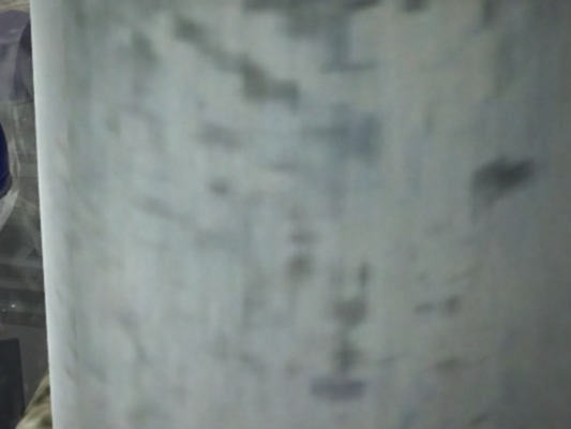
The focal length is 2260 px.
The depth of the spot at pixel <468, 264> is 52 centimeters.
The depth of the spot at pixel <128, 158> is 50 centimeters.
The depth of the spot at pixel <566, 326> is 55 centimeters.
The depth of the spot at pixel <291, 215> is 49 centimeters.
